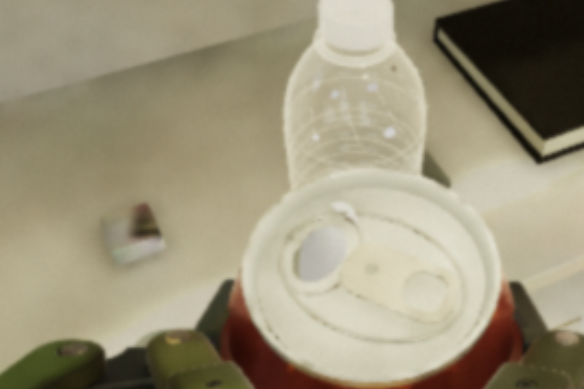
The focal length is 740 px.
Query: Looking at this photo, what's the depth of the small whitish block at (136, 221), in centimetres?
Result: 43.4 cm
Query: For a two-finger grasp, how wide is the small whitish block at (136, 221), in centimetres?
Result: 2.9 cm
